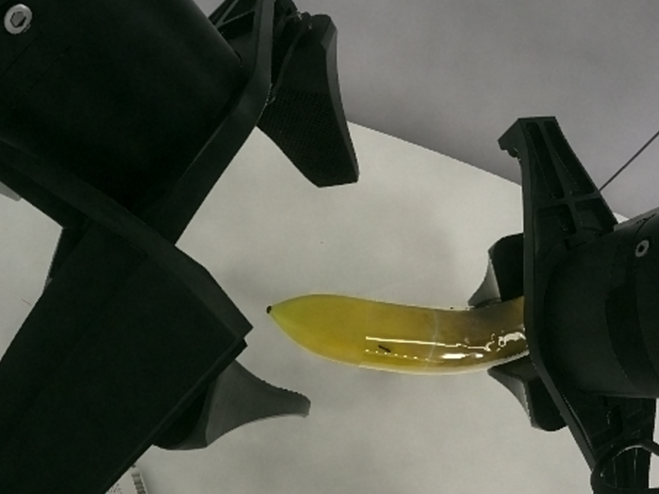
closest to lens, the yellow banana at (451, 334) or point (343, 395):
The yellow banana at (451, 334)
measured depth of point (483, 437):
28.3 cm
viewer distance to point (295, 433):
27.2 cm
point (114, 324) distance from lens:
6.6 cm
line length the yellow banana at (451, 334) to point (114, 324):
16.4 cm
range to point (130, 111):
7.4 cm
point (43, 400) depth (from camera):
6.3 cm
